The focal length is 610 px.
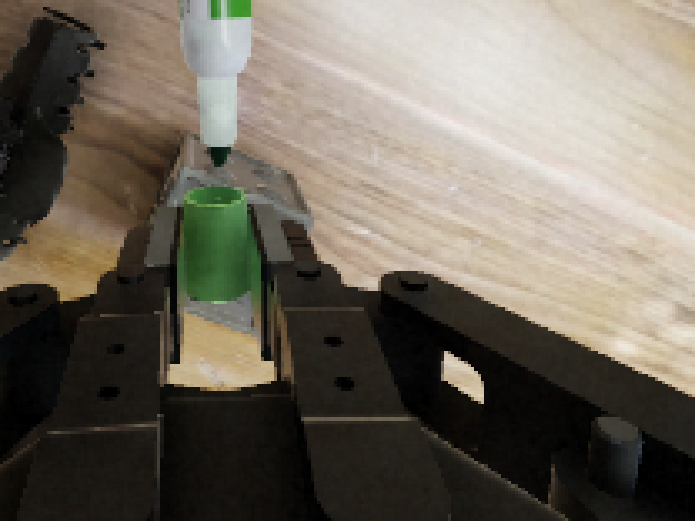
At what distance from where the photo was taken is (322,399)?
0.08m

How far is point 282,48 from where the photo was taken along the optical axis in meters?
0.24

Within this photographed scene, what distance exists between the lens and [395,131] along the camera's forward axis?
27.4 centimetres

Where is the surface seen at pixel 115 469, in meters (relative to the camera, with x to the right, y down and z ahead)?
(-0.023, 0.019, 0.060)

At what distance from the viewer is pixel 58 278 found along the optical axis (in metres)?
0.27

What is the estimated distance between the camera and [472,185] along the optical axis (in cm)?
29.5

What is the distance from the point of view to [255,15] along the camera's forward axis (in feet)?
0.77

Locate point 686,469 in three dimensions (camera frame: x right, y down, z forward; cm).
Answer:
(3.6, 2.1, 8.4)

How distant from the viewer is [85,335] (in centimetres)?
8.3

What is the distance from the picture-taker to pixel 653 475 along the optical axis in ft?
0.29
